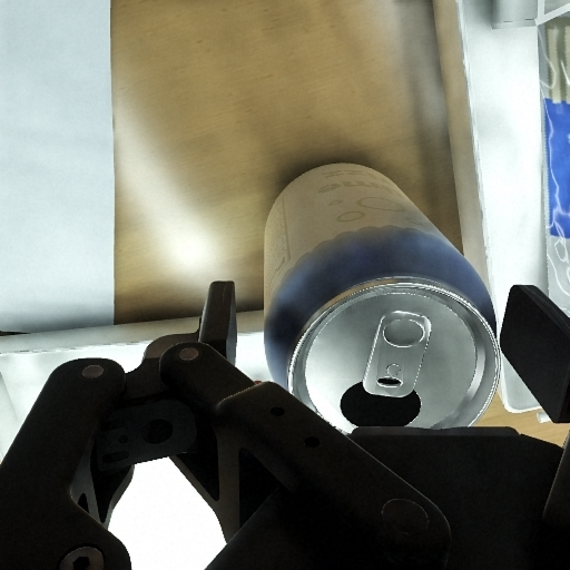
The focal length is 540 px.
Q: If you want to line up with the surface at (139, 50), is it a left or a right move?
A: Left.
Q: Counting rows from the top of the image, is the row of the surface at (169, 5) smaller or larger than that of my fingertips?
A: Smaller.
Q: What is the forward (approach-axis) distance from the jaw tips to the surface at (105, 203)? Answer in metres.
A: 0.082 m.
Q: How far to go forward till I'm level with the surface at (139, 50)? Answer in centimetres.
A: 8.5 cm.
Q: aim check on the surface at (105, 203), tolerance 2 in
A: No.
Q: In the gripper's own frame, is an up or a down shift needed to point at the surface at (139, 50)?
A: Up.
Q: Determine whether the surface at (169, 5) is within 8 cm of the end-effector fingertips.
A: No.
